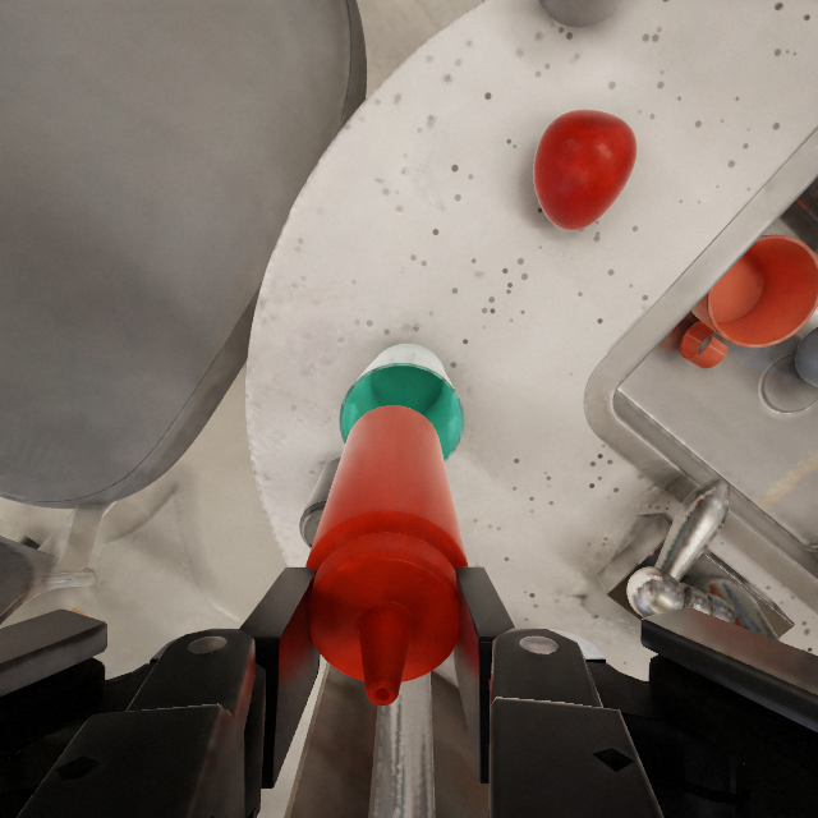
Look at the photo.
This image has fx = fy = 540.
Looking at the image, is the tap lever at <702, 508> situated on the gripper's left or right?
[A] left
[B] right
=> [B] right
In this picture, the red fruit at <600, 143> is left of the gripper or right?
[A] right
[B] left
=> [A] right
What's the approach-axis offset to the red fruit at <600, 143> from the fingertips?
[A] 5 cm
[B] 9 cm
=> [B] 9 cm
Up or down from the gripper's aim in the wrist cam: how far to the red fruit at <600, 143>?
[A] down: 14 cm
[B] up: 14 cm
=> [B] up: 14 cm
